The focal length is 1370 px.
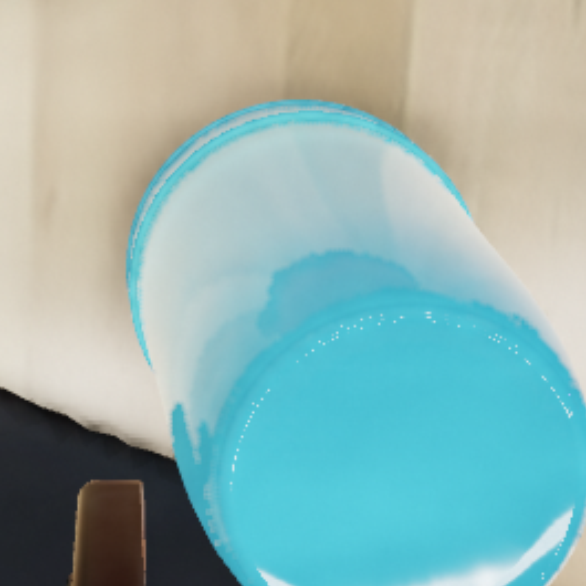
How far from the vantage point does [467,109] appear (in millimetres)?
290

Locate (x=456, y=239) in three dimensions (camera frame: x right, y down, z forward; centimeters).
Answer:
(2.4, -0.8, 19.9)

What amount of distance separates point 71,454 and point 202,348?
4.22 inches

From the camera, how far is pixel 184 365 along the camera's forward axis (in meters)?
0.198

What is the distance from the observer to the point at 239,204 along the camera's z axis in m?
0.227

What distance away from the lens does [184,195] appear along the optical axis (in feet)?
0.843

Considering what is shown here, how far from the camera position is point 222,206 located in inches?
9.16

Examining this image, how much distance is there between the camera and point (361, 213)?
203mm

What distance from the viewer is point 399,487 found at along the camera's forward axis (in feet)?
0.600

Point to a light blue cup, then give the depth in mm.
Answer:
[328, 244], 192 mm

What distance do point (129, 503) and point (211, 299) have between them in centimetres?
5.7

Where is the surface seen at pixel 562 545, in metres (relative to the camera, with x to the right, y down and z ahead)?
(0.036, 0.033, 0.186)

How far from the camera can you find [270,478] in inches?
7.08

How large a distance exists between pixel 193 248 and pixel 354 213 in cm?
3.6
